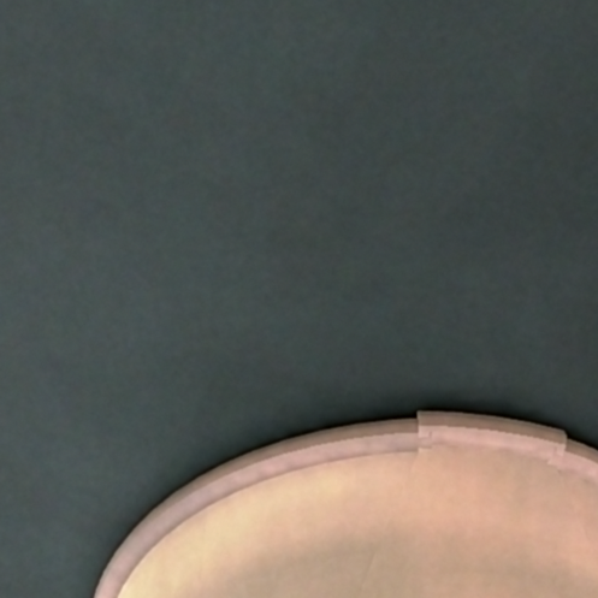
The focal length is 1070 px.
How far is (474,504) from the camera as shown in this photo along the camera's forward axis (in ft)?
0.283

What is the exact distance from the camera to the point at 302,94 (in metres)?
0.076

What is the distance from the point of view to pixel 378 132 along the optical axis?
0.255 ft

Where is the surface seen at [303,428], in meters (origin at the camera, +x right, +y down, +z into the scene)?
(0.000, 0.012, 0.096)

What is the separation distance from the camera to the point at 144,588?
9.8 centimetres

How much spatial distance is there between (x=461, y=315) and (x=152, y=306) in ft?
0.082

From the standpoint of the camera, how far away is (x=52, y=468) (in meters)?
0.101

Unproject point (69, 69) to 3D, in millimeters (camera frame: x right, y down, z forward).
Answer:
(-15, -15, 77)

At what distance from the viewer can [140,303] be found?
88 millimetres

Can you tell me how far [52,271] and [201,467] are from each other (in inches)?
0.93

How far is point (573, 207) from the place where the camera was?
3.14 inches

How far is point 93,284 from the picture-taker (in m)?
0.088

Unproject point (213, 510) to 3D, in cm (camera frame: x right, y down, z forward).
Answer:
(-0.8, 1.9, 9.6)

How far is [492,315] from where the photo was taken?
0.086m
